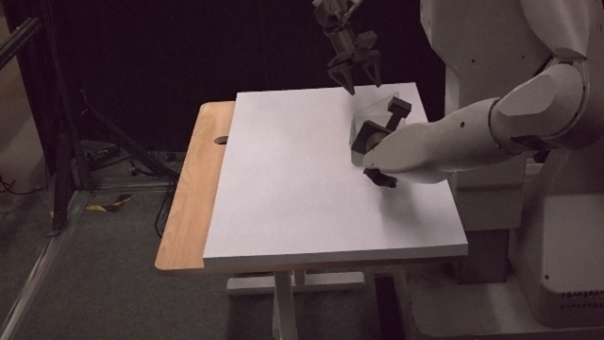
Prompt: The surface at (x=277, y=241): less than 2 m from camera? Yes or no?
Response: Yes

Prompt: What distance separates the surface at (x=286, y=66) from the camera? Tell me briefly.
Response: About 2.99 m.

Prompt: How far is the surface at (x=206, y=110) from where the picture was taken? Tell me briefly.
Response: It's 2.10 m away.

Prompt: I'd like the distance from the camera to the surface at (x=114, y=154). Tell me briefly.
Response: Depth: 3.17 m.

